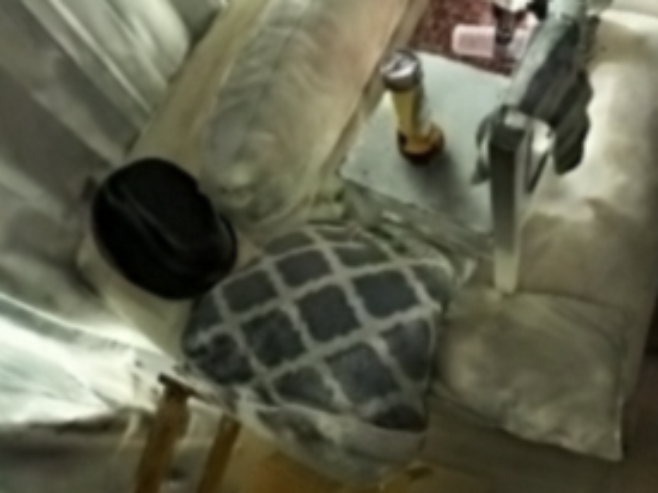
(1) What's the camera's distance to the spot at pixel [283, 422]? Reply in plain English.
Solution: The estimated depth of the spot at pixel [283, 422] from the camera is 75.2 centimetres.
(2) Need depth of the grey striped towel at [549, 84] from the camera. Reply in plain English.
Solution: The grey striped towel at [549, 84] lies at roughly 50.2 centimetres from the camera.
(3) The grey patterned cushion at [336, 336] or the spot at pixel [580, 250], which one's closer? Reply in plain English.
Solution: In the comparison between the spot at pixel [580, 250] and the grey patterned cushion at [336, 336], the closer to the camera is the grey patterned cushion at [336, 336].
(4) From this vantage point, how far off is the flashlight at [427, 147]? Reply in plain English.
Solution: From the lens, the flashlight at [427, 147] is about 73.3 centimetres away.
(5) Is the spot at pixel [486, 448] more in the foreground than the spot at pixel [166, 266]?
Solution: No
